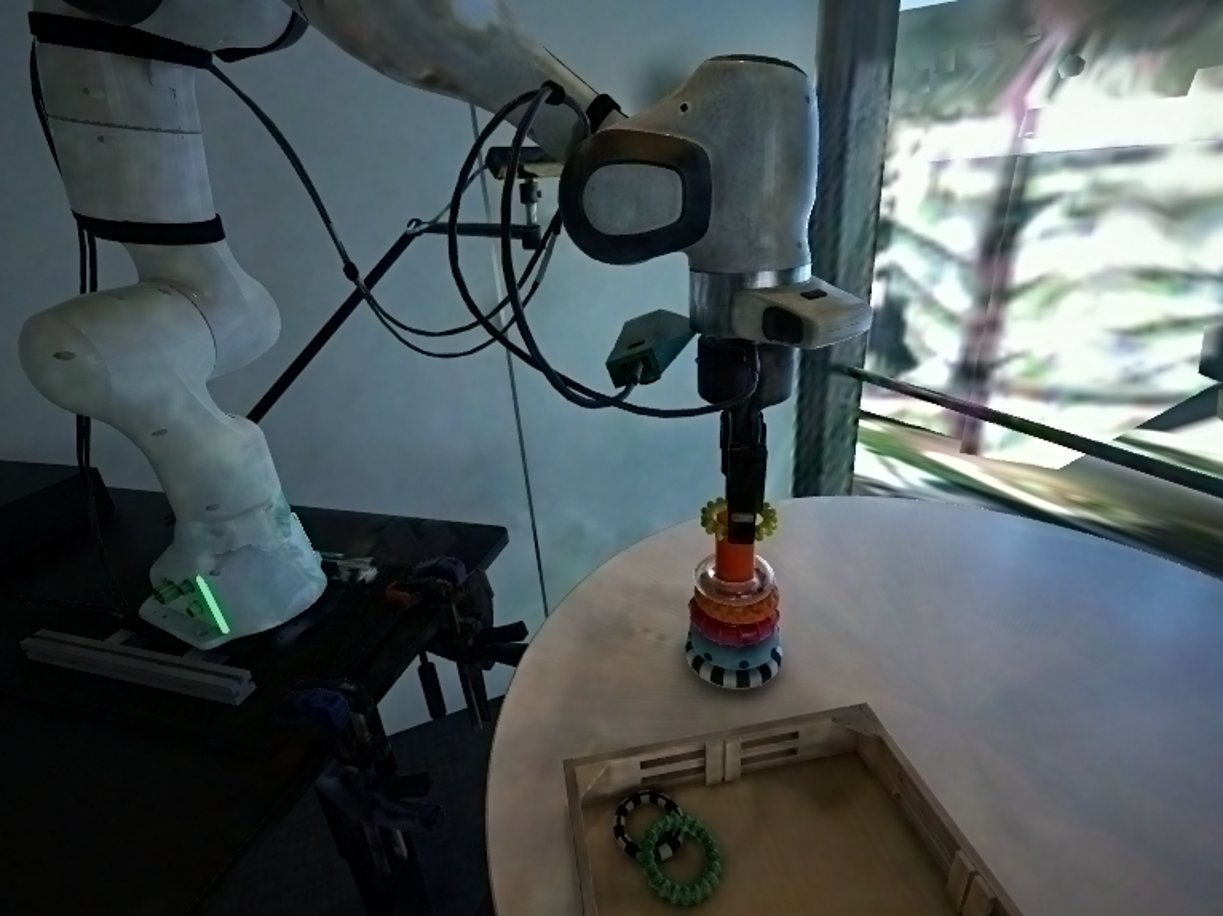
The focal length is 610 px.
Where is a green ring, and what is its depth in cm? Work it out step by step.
Location: (693, 827)
Endpoints: (648, 881), (711, 836)
Size in the image = √((711 − 648)² + (881 − 836)²) = 77 px
True size ≈ 6.2 cm
Depth = focal length × true size ÷ size in the image = 610 × 6.2 ÷ 77 = 49.1 cm
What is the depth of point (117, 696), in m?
0.67
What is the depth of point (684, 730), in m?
0.61
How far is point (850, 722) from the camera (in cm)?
53.8
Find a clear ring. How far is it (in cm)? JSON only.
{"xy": [722, 596], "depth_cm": 60.8}
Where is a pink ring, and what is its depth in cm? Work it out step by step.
Location: (728, 631)
Endpoints: (690, 617), (774, 630)
Size in the image = √((774 − 690)² + (630 − 617)²) = 85 px
True size ≈ 8.7 cm
Depth = focal length × true size ÷ size in the image = 610 × 8.7 ÷ 85 = 62.4 cm
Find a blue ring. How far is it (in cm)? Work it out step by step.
Location: (714, 651)
Endpoints: (693, 645), (777, 648)
Size in the image = √((777 − 693)² + (648 − 645)²) = 84 px
True size ≈ 8.7 cm
Depth = focal length × true size ÷ size in the image = 610 × 8.7 ÷ 84 = 63.2 cm
